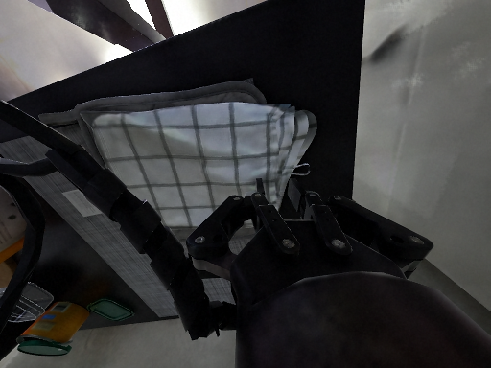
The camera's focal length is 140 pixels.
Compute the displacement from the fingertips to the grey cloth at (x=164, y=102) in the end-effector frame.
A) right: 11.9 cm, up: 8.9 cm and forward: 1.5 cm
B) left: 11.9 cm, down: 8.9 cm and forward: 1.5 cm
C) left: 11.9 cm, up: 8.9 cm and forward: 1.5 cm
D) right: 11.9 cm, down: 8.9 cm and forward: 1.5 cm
C)
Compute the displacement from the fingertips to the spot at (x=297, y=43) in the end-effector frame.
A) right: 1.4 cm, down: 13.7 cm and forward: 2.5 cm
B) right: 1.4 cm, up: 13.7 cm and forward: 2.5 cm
B)
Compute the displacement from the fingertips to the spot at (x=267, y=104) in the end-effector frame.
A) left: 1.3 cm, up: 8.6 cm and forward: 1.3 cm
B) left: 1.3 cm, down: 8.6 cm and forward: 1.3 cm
A)
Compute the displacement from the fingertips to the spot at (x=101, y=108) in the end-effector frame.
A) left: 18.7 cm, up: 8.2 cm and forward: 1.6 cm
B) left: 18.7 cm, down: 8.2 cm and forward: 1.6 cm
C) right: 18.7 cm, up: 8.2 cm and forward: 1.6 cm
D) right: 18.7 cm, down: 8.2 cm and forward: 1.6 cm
A)
